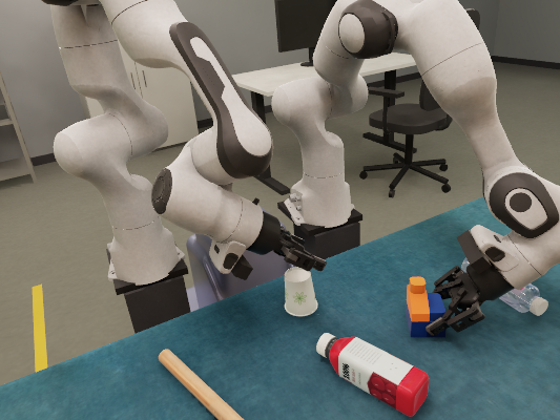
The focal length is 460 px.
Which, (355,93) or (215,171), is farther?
(355,93)

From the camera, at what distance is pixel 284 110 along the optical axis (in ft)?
3.593

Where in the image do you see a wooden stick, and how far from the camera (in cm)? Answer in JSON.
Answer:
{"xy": [187, 377], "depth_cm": 79.7}

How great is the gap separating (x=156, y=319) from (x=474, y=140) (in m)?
0.820

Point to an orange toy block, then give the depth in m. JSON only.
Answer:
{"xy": [422, 311], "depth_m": 0.847}

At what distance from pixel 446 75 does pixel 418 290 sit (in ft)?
1.266

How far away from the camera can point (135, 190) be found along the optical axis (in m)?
0.998

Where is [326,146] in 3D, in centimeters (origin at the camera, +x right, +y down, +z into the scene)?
(11.6, -16.0, 116.2)

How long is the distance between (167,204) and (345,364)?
0.392 meters

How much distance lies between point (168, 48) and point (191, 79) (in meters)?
0.057

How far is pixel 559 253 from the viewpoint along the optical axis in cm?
74.9

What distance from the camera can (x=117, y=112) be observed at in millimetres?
965

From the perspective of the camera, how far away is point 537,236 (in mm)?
756

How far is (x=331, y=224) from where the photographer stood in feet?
4.096

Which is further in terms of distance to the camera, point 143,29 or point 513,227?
point 513,227

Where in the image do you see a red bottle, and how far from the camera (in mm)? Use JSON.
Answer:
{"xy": [386, 383], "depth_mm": 719}

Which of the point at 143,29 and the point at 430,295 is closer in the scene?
the point at 143,29

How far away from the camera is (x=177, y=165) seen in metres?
0.730

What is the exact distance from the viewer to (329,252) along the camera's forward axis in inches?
50.35

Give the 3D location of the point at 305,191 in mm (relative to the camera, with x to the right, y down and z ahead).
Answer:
(68, -50, 1247)
